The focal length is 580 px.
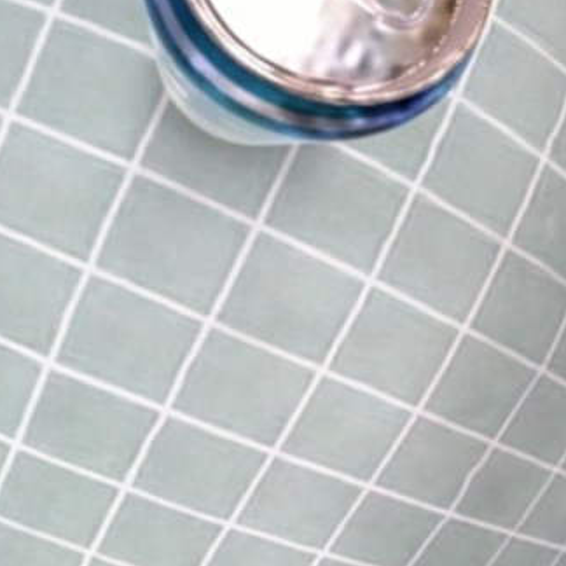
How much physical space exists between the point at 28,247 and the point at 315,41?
140mm

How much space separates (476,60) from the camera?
203mm

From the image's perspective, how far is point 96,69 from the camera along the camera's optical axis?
0.581ft

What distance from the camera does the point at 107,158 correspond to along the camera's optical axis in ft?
0.613

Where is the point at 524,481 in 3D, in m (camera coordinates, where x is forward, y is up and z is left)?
(0.257, -0.094, -0.120)

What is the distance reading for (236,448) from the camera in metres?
0.220

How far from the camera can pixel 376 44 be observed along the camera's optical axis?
0.296 feet

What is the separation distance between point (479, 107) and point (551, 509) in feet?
0.655

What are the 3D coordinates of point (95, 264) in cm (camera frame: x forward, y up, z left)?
(19.4, 0.6, 6.5)

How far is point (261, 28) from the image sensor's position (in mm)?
86

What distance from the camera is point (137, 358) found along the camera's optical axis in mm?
205

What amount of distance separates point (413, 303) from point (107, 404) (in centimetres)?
12.2

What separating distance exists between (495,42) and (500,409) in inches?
5.95

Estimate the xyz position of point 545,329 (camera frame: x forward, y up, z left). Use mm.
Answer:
(236, -19, -115)

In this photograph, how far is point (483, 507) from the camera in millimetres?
255

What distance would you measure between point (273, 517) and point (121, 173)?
0.501 ft

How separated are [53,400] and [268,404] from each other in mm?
81

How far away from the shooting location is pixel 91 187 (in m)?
0.188
